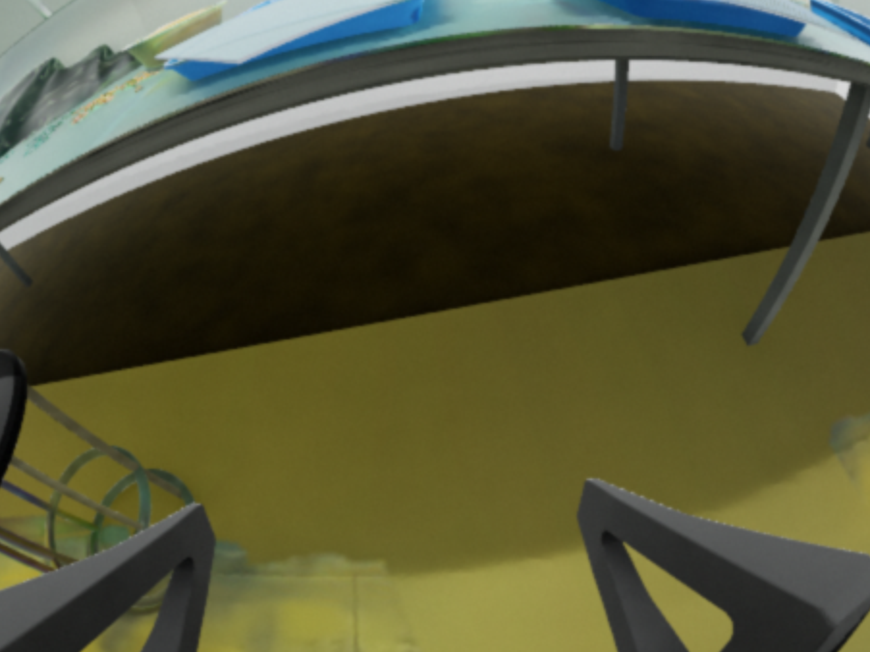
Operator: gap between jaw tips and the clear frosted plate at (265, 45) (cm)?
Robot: about 31.6 centimetres
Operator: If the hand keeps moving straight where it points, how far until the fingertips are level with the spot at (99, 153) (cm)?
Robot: about 31.8 centimetres
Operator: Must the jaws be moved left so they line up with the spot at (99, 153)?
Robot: yes
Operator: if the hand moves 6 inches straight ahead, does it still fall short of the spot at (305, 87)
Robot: yes
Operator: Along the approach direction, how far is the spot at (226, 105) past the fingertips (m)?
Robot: about 0.304 metres
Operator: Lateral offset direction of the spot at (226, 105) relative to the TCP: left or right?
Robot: left
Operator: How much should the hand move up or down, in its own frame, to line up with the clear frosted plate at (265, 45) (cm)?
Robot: up by 19.0 centimetres
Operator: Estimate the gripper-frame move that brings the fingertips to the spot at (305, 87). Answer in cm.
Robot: left by 6.5 centimetres, up by 16.7 centimetres and forward by 30.0 centimetres
